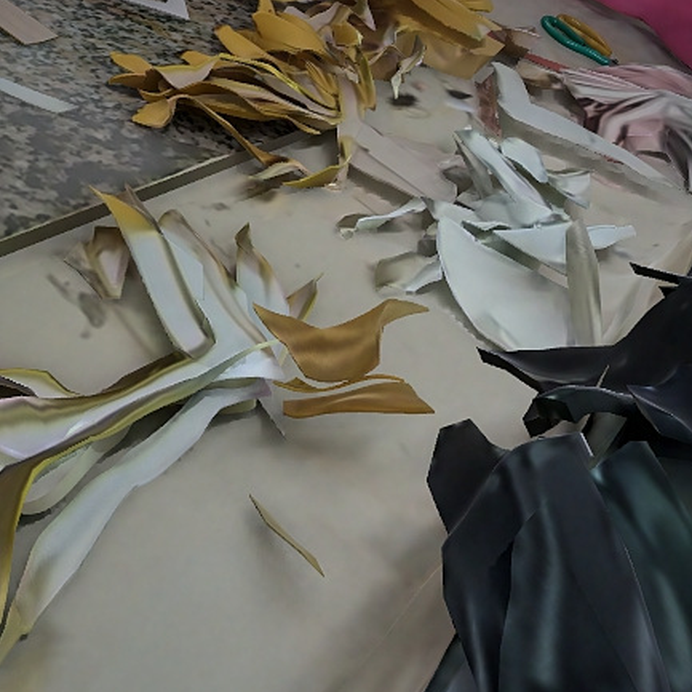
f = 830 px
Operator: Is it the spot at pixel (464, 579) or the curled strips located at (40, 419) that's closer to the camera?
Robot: the spot at pixel (464, 579)
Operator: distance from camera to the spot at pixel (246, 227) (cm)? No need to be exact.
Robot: approximately 54 centimeters
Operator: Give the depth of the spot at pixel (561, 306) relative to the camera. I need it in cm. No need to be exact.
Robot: approximately 60 centimeters
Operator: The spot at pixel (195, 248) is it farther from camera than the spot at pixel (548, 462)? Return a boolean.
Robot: true
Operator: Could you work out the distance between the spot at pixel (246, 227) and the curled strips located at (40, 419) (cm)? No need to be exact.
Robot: approximately 21 centimeters
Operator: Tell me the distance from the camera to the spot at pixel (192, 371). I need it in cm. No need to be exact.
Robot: approximately 42 centimeters
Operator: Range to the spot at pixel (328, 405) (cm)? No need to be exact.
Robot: approximately 43 centimeters
